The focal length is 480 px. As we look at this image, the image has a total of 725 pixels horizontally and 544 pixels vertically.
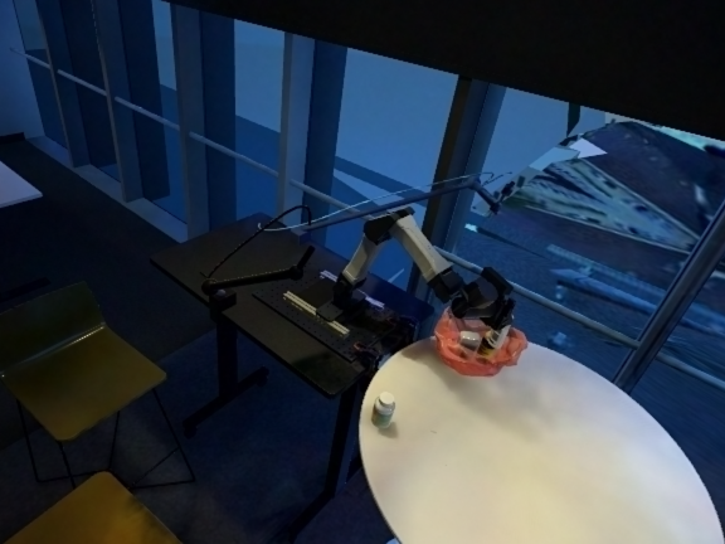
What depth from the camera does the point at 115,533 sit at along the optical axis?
1289mm

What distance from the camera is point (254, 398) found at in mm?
2627

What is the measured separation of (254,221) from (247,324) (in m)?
0.697

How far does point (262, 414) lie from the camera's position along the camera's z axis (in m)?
2.546

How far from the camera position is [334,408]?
266.0 centimetres

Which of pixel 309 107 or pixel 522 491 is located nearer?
pixel 522 491

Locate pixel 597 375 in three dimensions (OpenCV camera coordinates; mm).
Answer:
(745, 332, 1605)

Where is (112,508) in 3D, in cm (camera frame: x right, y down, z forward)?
(-73.1, 69.2, 133.8)

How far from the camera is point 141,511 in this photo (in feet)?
4.367

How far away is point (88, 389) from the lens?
1663 millimetres

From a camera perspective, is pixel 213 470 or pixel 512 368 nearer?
pixel 512 368

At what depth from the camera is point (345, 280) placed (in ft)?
5.023

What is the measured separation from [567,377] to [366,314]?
2.171 feet

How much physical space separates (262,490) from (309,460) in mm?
275

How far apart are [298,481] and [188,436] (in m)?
0.595

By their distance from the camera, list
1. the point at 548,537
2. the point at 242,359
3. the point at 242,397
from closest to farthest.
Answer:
1. the point at 548,537
2. the point at 242,397
3. the point at 242,359

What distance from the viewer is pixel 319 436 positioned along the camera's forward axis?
2496 millimetres
